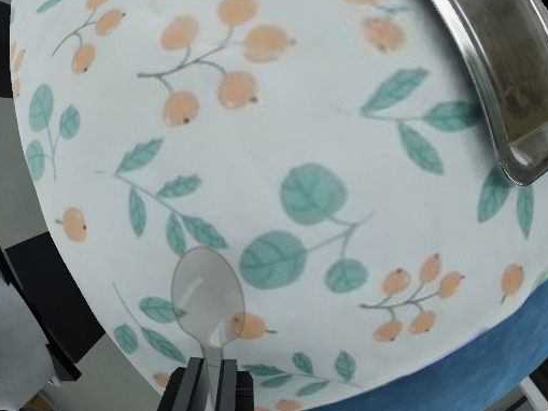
Along the camera's viewing axis, the clear grey spoon near (209, 303) is 0.09 metres out.
The segment joining the clear grey spoon near (209, 303) and the spot at pixel (176, 245) has a length of 0.04 metres.
The camera's distance to the silver metal tray near (485, 61) comes out to 0.09 metres.
